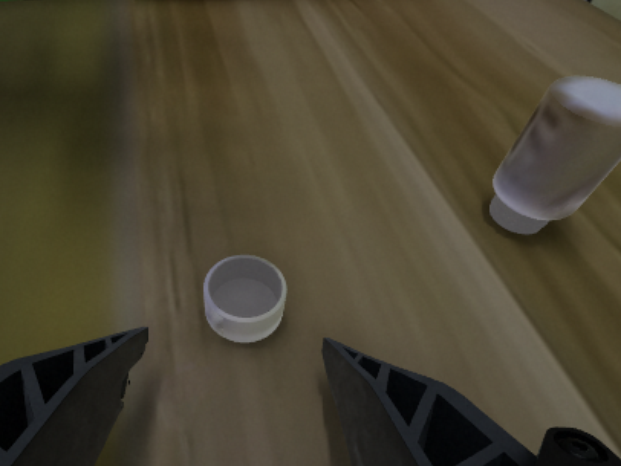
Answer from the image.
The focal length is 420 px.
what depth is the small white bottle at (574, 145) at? About 0.16 m from the camera.
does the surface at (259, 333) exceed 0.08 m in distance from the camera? yep
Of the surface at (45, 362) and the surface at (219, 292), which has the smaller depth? The surface at (45, 362) is closer.
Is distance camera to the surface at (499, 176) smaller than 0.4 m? yep
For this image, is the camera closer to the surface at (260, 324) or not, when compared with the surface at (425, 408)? nope
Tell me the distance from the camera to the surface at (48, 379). Its depth is about 0.08 m.
